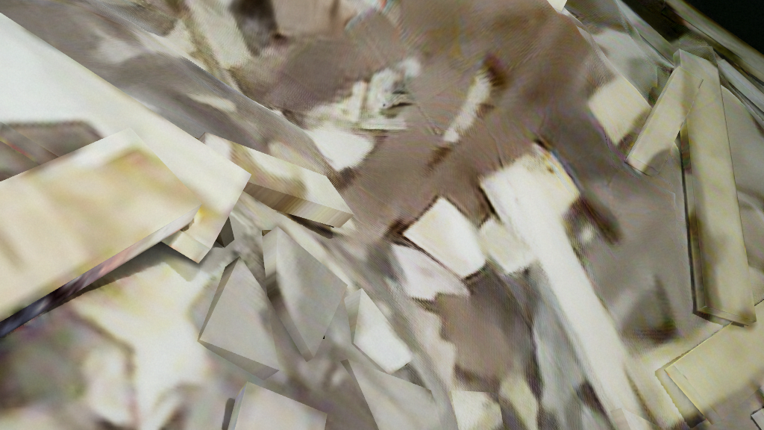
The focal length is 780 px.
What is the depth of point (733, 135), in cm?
142.9
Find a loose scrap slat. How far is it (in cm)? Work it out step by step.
Pixel: (130, 212)
Edge pixels: (37, 165), (103, 275)
Apparent span = √((103 − 37)² + (275 − 165)²) = 128 px
True span ≈ 5.4 cm
Distance = focal length × true span / apparent span = 780 × 5.4 / 128 = 32.9 cm
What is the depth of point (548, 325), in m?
0.929
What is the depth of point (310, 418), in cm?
37.4
